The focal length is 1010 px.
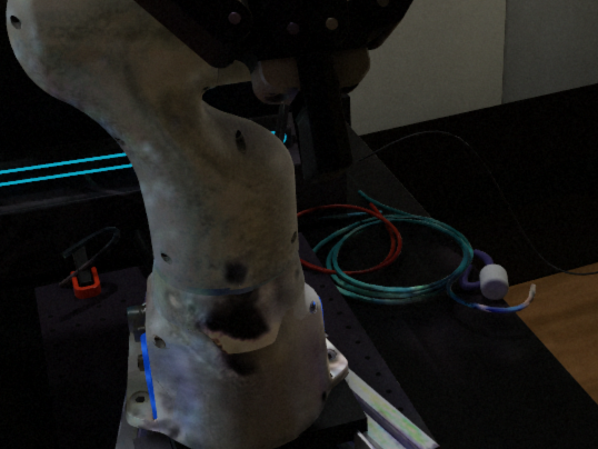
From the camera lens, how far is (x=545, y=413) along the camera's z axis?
901 millimetres

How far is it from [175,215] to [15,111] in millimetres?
476

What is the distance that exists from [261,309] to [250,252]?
0.051 meters

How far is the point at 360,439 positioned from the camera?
80.2 cm

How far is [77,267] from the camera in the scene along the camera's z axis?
3.545 feet

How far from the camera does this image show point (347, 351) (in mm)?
970

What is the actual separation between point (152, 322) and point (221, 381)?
69 mm

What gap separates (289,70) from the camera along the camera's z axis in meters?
0.313

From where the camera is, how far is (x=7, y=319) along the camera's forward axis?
1056 millimetres

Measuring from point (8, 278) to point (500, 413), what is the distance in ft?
1.801

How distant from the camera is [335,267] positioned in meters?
1.074

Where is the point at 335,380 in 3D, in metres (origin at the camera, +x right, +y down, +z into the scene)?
(0.029, 0.127, 0.838)

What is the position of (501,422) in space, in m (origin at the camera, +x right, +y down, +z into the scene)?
(0.175, 0.171, 0.893)

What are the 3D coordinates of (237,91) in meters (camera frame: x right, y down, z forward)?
(-0.071, -0.153, 1.152)

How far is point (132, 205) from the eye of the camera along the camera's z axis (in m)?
1.110

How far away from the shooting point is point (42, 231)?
3.588 feet

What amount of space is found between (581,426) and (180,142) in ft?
1.491
